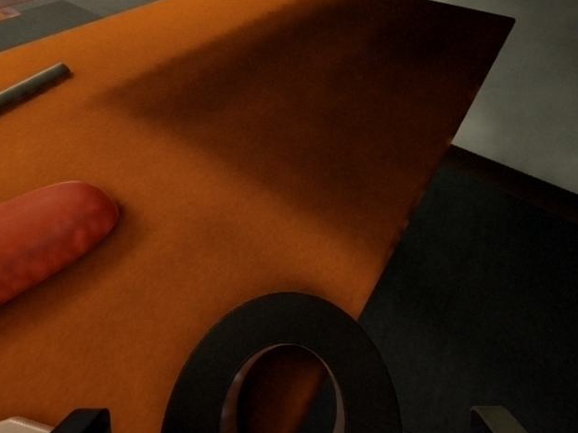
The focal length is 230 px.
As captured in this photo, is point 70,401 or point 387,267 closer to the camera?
point 70,401

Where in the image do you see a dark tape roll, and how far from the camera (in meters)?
[262, 324], 0.077 meters

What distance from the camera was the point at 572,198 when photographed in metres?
0.620

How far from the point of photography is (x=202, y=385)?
2.77 inches

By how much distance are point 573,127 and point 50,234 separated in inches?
38.61

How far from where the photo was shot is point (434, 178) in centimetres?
79.2

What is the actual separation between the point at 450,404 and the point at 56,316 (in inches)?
27.89

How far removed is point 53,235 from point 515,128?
3.150ft

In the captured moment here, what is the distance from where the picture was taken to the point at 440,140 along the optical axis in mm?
138

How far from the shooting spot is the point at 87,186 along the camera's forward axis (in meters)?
0.114

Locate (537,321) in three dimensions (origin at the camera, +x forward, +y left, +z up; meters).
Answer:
(0.546, -0.659, -0.273)

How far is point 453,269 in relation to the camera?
62.8 cm

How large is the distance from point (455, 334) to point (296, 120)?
0.685m

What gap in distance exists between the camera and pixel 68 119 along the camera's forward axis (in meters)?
0.171

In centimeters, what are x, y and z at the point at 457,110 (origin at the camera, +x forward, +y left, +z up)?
(15.1, -12.7, 7.9)

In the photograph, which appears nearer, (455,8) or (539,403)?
(455,8)

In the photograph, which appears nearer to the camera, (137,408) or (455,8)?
(137,408)

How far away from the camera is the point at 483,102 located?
1.977ft
